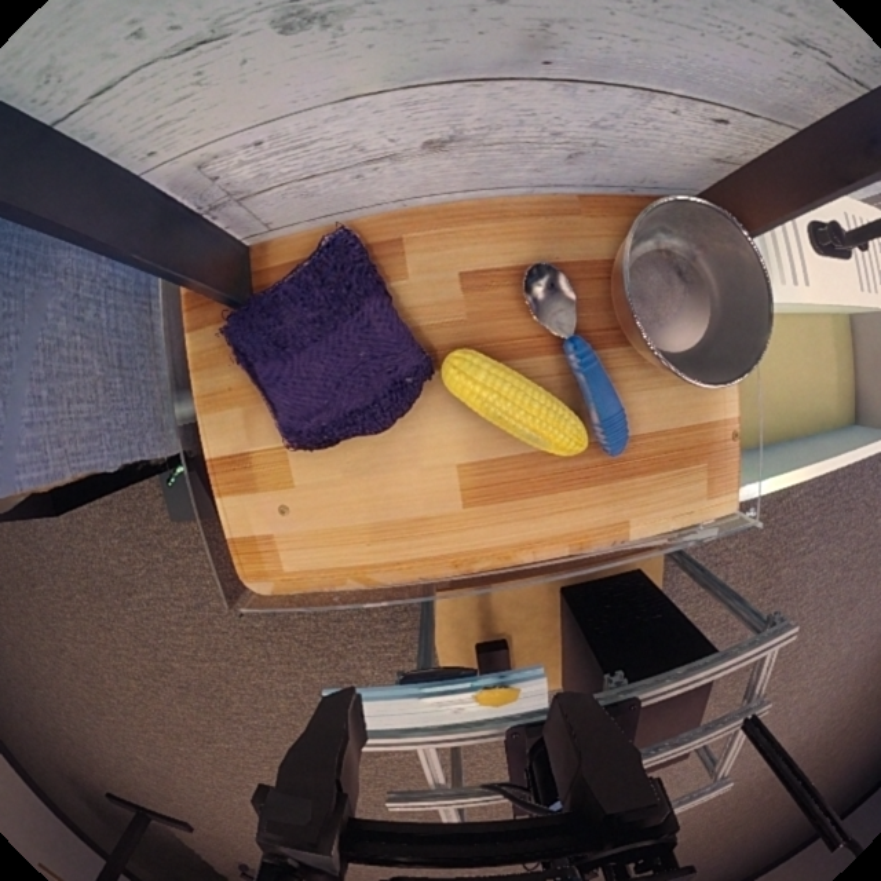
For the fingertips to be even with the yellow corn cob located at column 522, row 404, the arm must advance 13 cm.
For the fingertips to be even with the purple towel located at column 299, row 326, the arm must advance 15 cm.
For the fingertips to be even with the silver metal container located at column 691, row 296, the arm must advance 16 cm.
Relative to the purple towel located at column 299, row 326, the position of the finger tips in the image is lower.
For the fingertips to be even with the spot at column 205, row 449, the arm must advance 16 cm.
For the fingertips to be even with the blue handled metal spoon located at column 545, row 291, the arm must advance 16 cm.
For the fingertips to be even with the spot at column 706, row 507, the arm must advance 16 cm.
